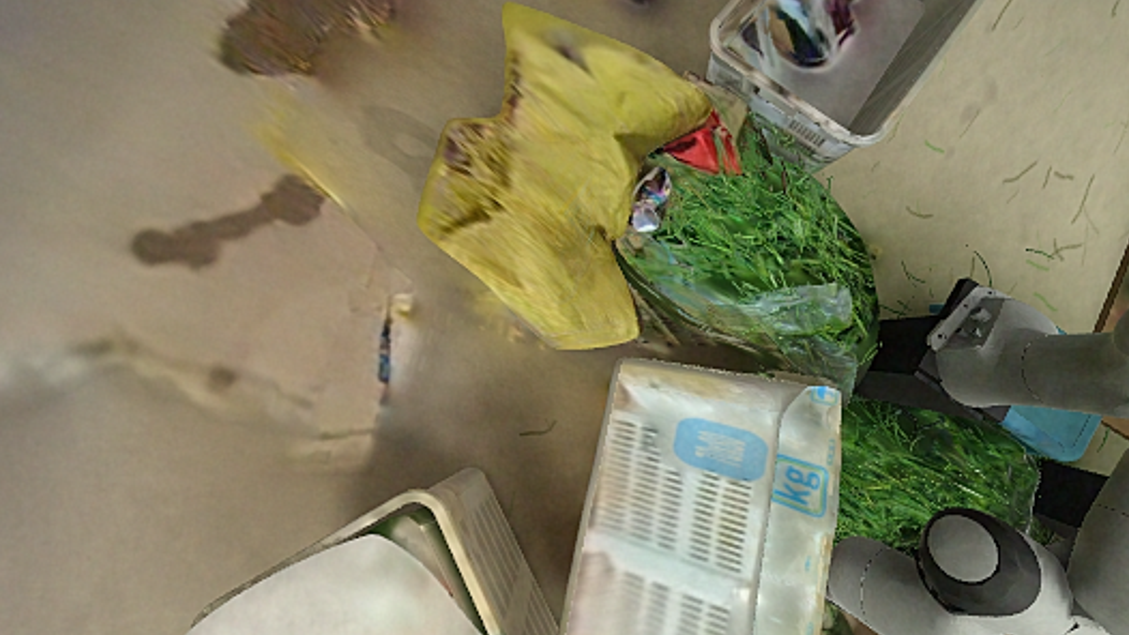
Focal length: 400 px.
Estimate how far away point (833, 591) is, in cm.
60.0
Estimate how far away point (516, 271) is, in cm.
81.7
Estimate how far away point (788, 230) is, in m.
0.858
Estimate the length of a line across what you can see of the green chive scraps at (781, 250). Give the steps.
True size ≈ 48.4 cm
Edge pixels: (716, 341), (833, 178)
Size in the image = √((833 - 716)² + (341 - 178)²) = 201 px
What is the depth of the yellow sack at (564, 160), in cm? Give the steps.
True size ≈ 67.4 cm
Edge pixels: (515, 315), (605, 36)
Size in the image = √((605 - 515)² + (315 - 36)²) = 293 px
Distance from the camera = focal length × true size / size in the image = 400 × 67.4 / 293 = 92.0 cm
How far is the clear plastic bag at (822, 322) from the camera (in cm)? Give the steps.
True size ≈ 17.1 cm
Edge pixels: (788, 357), (851, 294)
Size in the image = √((851 - 788)² + (357 - 294)²) = 89 px
Distance from the camera = focal length × true size / size in the image = 400 × 17.1 / 89 = 76.9 cm
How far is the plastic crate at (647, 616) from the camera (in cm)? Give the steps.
True size ≈ 28.5 cm
Edge pixels: (575, 549), (757, 588)
Size in the image = √((757 - 575)² + (588 - 549)²) = 186 px
Distance from the camera = focal length × true size / size in the image = 400 × 28.5 / 186 = 61.3 cm
